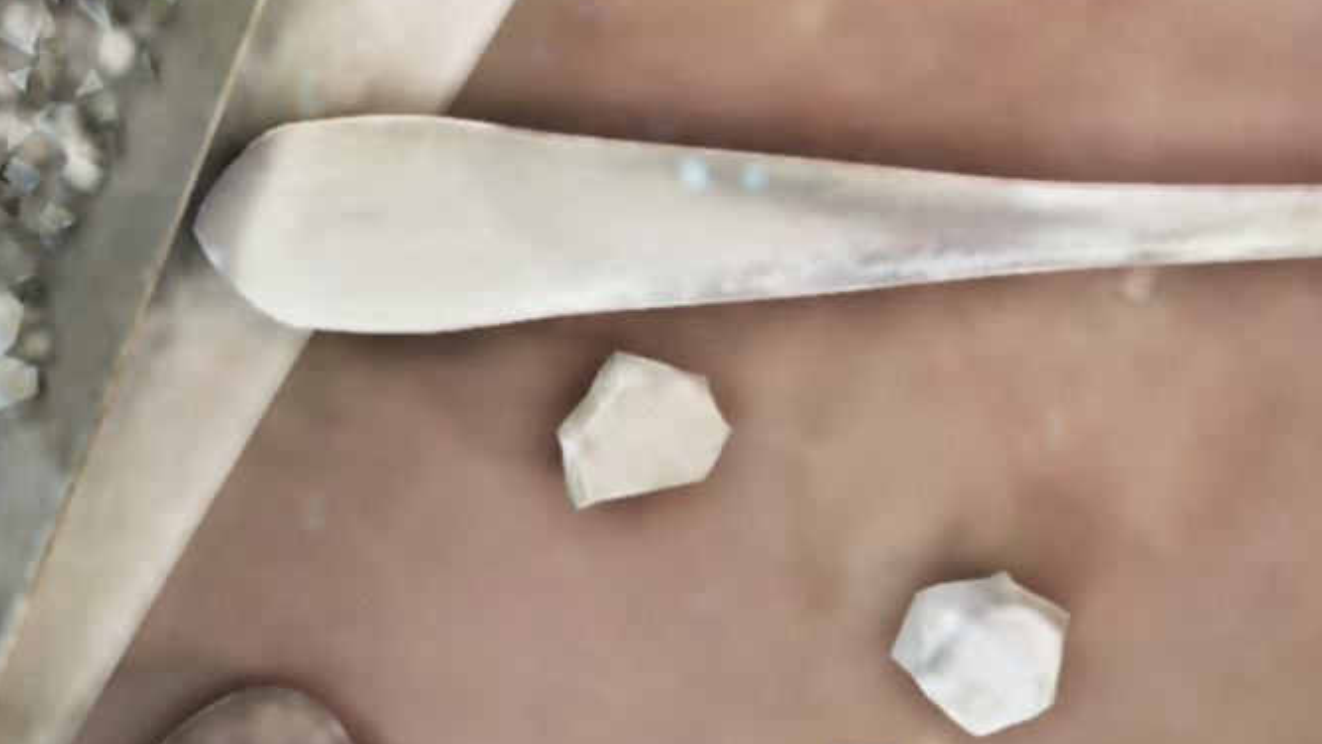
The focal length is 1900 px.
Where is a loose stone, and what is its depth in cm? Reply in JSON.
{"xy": [950, 647], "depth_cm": 20.6}
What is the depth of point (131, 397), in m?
0.21
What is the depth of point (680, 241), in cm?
19.7
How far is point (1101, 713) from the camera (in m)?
0.21
